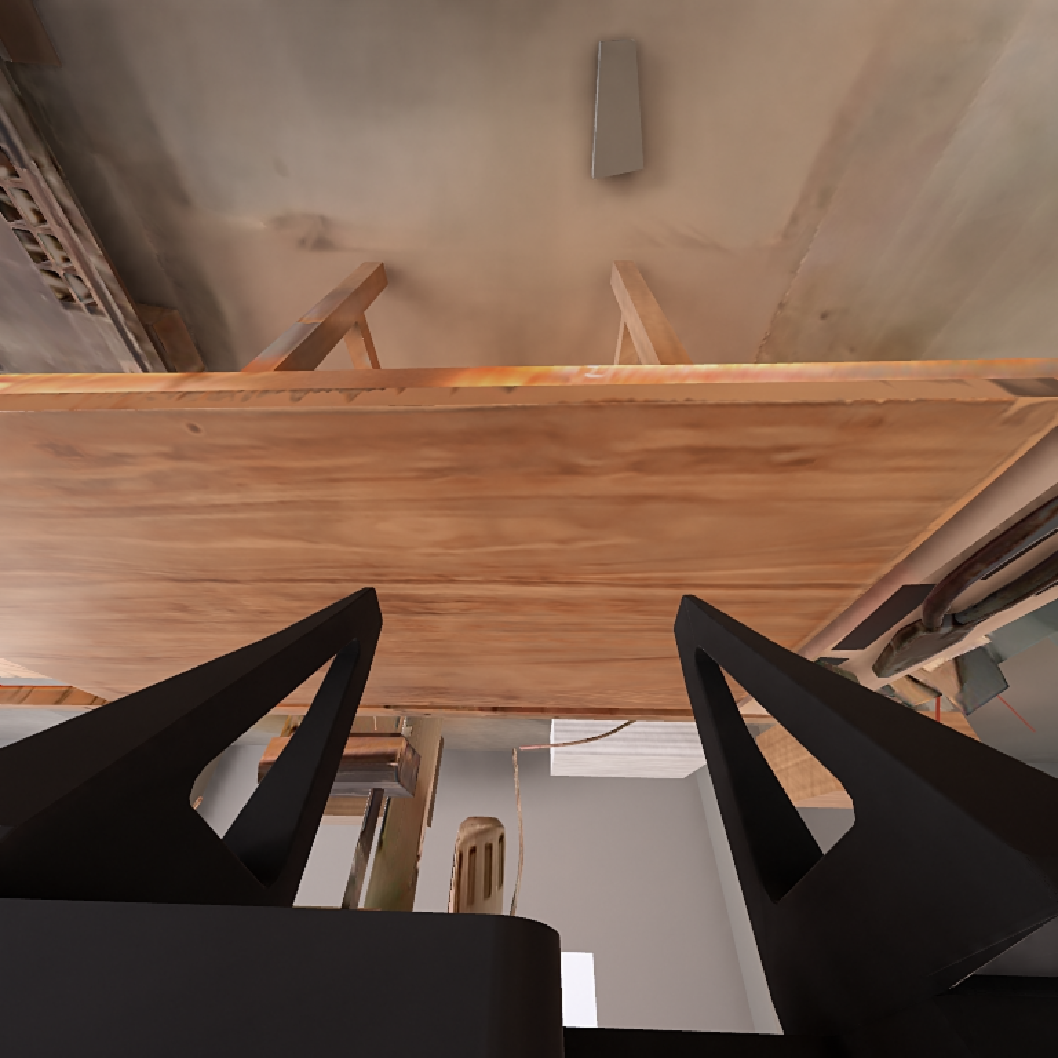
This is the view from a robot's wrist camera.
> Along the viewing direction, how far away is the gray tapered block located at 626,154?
~64.7 centimetres
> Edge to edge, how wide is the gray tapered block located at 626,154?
~7.2 centimetres
